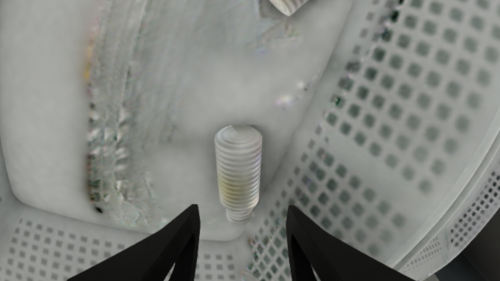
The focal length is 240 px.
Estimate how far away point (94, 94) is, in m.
0.12
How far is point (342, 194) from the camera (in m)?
0.14
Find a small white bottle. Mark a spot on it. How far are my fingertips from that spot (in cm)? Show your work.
Where the fingertips would meet: pixel (243, 214), depth: about 11.5 cm
Small white bottle: pixel (242, 169), depth: about 13.9 cm
Ahead = object depth - fingertip depth = 13.9 - 11.5 = 2.4 cm
Right of the fingertips: about -0.1 cm
Down from the fingertips: about -2.0 cm
Total distance = sqrt(ahead^2 + right^2 + down^2) = sqrt(2.4^2 + (-0.1)^2 + (-2.0)^2) = 3.1 cm
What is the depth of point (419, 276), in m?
0.24
